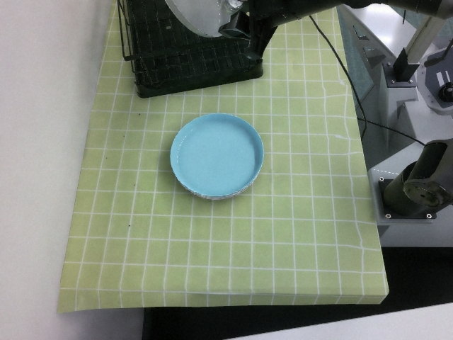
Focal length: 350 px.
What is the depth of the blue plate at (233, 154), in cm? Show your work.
True span ≈ 18.8 cm
Edges: (169, 154), (264, 154)
Span in pixels = 264 - 169 = 95 px
Depth = focal length * true span / span in pixels = 350 * 18.8 / 95 = 69.3 cm
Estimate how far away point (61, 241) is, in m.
0.640
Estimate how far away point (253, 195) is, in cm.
69.4
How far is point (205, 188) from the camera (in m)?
0.678
